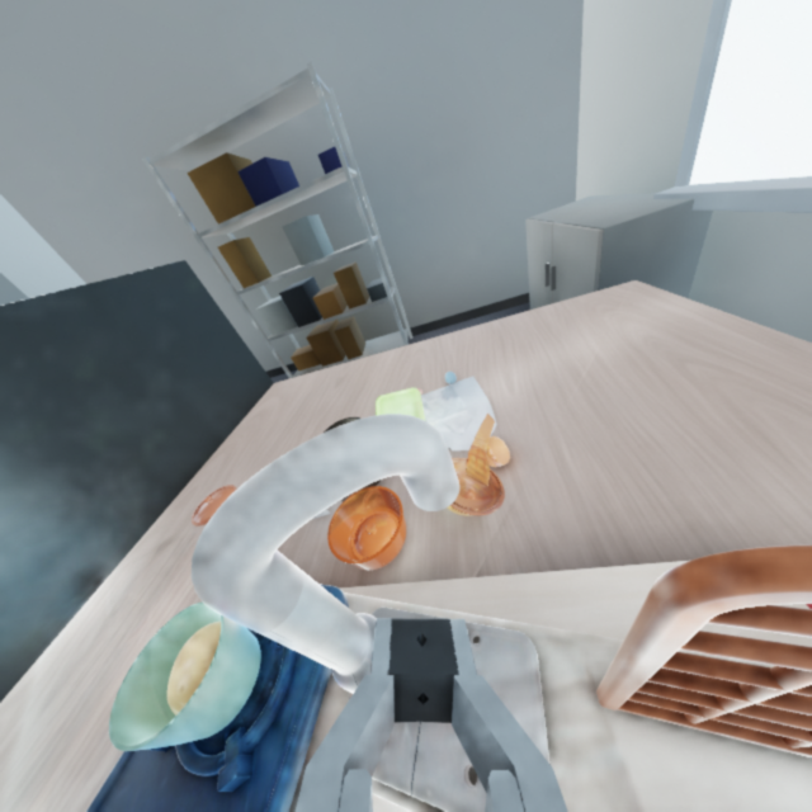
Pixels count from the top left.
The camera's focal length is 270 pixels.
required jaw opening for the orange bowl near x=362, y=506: 0.093 meters
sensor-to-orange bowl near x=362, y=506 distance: 0.359 meters
